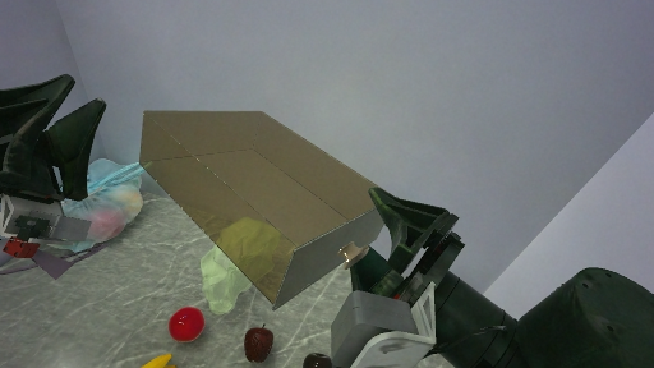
By my estimate, the red fake fruit at column 190, row 318 is 64 cm from the camera.
By my estimate, the dark red brown fruit at column 253, row 339 is 65 cm from the camera.
By my estimate, the spot at pixel column 313, row 337 is 73 cm from the camera.
By my estimate, the spot at pixel column 55, row 185 is 36 cm from the camera.
By my estimate, the spot at pixel column 507, row 357 is 20 cm from the camera.
By my estimate, the transparent brown box at column 282, row 205 is 24 cm from the camera.
